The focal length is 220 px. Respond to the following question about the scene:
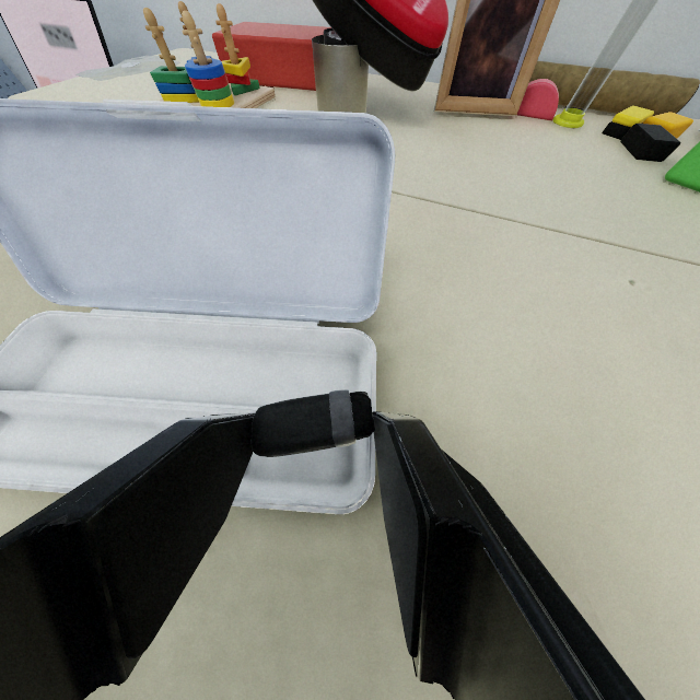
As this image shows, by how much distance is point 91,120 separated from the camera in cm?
9.6

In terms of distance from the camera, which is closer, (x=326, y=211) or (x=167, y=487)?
(x=167, y=487)

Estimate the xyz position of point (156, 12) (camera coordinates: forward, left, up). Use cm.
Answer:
(49.0, 42.7, 74.6)

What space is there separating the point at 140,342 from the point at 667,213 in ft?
1.53

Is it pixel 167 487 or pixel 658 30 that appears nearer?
pixel 167 487

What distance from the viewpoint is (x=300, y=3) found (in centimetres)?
40.2

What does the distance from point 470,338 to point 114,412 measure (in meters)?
0.20

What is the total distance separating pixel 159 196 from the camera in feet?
0.36

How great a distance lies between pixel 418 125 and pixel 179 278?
1.269 ft

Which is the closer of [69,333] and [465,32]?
[69,333]

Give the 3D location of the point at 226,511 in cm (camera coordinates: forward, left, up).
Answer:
(5.7, 3.2, -4.2)

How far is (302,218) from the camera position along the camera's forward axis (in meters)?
0.11

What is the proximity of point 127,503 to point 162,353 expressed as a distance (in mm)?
134

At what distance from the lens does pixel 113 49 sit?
1.916 ft

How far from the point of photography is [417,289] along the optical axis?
0.17 metres

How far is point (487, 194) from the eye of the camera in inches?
9.07

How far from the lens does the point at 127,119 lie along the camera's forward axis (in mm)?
94
